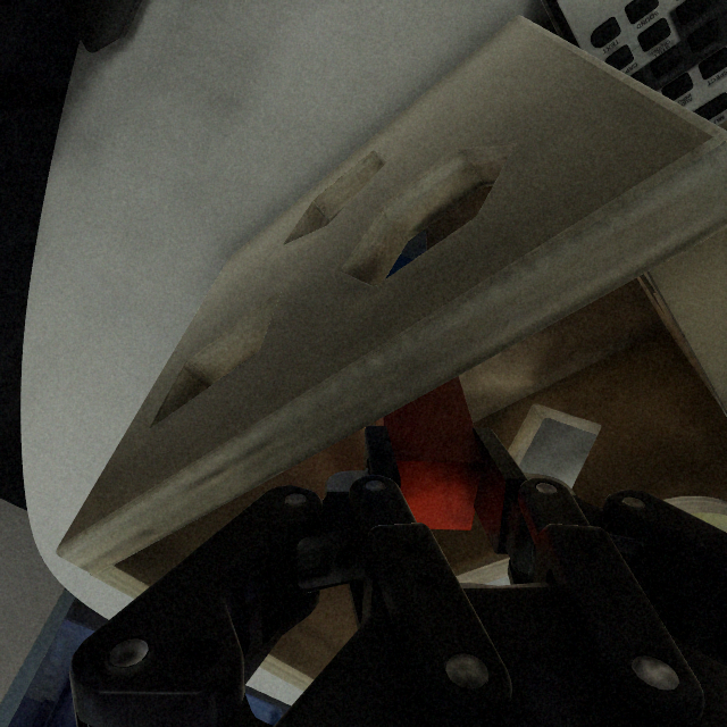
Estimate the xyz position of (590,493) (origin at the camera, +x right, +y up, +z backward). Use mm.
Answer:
(81, -46, -191)

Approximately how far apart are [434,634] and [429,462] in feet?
0.26

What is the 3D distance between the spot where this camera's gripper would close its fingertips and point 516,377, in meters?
0.09

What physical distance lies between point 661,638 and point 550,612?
0.059ft

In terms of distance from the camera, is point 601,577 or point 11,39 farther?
point 11,39

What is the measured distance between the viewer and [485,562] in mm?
200

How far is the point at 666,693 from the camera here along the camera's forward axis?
0.225 ft

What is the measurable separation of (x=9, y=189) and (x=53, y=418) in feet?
3.09

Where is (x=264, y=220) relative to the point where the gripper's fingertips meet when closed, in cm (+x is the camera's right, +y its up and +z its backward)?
(-6.0, 8.7, -4.4)

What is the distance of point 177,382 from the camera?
147 millimetres

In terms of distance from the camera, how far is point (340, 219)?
14.4 centimetres

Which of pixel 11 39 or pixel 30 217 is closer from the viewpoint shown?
pixel 11 39

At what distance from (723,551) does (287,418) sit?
3.55 inches

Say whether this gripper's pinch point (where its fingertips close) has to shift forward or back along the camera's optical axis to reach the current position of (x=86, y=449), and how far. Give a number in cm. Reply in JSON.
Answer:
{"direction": "forward", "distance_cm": 13.7}

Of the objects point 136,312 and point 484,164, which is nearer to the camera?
point 484,164

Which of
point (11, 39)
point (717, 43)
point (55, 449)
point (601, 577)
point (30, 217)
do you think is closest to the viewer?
point (601, 577)

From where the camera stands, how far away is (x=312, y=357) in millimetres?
92

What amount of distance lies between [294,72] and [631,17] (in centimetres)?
10.4

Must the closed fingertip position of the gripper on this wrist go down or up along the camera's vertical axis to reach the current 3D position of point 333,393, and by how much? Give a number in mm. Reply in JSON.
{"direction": "up", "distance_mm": 25}

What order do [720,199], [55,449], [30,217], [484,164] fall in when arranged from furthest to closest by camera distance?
[30,217] > [55,449] > [484,164] > [720,199]

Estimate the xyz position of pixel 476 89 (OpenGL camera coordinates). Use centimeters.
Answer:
(3.0, 7.2, -14.0)

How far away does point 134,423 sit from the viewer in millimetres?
145

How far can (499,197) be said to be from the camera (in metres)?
0.09

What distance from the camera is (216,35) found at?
0.18m

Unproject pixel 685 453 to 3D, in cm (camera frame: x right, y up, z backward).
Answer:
(10.6, -3.0, -17.7)

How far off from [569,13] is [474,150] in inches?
3.01

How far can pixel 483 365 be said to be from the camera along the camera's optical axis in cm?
23.6
